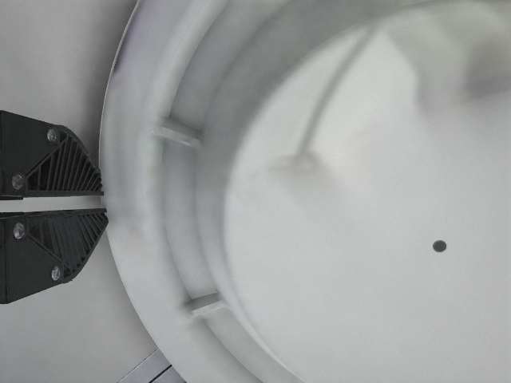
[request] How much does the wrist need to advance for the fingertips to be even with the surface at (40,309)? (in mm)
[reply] 32 millimeters.
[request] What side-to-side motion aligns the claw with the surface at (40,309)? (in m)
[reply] Left 0.039 meters.
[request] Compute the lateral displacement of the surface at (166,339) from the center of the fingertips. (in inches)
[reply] Right 1.3 inches.
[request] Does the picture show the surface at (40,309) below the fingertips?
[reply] Yes.
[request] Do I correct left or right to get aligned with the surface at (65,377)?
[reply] Left.
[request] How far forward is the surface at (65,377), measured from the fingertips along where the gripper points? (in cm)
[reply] 4.2 centimeters.
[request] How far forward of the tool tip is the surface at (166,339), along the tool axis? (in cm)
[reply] 1.0 centimeters.
